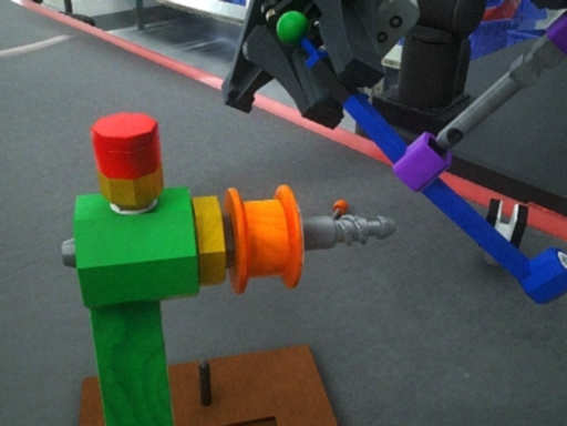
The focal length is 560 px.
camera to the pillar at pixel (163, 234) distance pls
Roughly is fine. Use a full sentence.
The pillar at pixel (163, 234) sits 15 centimeters from the camera.
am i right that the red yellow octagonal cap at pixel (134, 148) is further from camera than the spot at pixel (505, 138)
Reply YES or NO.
NO
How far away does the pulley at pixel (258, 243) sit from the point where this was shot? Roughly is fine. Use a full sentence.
The pulley at pixel (258, 243) lies at roughly 16 centimeters from the camera.
